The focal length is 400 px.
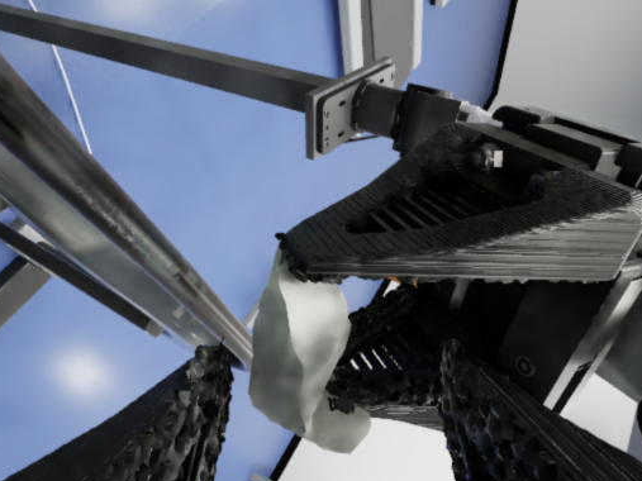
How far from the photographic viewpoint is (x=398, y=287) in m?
0.165

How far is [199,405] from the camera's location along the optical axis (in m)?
0.082

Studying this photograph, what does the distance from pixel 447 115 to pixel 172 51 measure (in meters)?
0.473

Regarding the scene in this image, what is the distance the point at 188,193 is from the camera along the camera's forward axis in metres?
1.793

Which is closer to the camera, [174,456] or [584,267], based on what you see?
[174,456]

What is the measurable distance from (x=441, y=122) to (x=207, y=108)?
1458 mm

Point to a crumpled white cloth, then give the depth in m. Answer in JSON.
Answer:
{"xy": [290, 382], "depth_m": 0.087}

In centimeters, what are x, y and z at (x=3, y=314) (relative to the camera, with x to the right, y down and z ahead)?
(-95.3, 22.6, 124.5)

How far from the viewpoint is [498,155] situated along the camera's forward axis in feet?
0.385

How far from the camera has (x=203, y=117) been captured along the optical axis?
1.728 m

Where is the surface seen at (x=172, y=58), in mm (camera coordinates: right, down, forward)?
(-241, -296, 693)

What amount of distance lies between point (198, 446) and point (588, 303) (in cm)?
10.3

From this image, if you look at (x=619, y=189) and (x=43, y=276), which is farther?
(x=43, y=276)

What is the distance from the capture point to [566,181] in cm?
9.6

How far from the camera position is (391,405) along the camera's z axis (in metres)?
0.112

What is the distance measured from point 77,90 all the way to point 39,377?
1.012m

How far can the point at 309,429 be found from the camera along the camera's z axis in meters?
0.095

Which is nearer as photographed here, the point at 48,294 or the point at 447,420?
the point at 447,420
